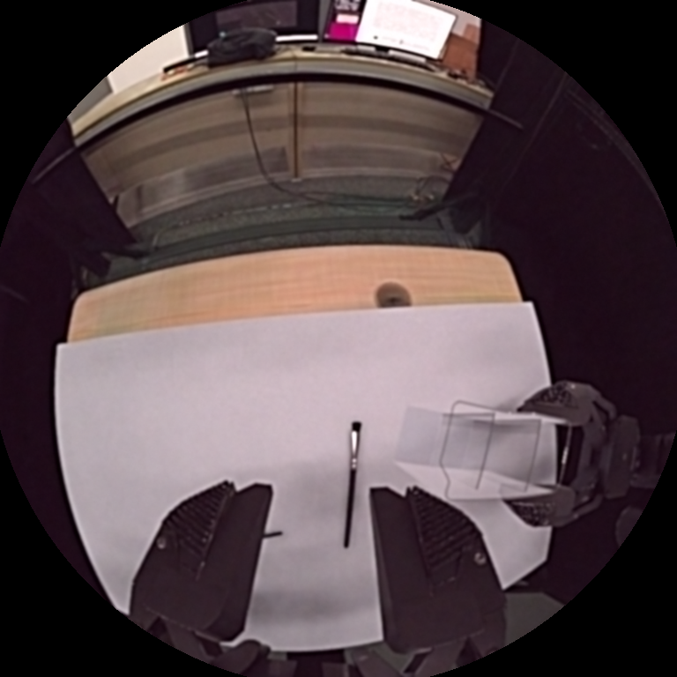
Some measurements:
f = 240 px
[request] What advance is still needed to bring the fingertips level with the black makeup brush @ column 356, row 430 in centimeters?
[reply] 11.3 cm
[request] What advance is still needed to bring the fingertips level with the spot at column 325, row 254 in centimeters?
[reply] 23.1 cm
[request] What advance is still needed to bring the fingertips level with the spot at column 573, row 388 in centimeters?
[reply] 3.9 cm
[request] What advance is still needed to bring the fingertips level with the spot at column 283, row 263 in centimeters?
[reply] 21.9 cm
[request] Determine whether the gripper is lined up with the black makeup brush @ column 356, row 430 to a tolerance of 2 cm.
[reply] no
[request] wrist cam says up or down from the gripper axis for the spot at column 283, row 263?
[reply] up
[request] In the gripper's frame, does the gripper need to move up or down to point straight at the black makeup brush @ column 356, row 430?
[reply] down
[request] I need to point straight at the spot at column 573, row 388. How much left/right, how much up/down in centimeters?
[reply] right 22.7 cm; up 2.4 cm
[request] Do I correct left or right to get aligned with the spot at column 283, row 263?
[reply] left
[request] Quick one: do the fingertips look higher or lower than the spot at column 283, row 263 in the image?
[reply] lower
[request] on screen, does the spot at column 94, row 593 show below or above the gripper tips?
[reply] below
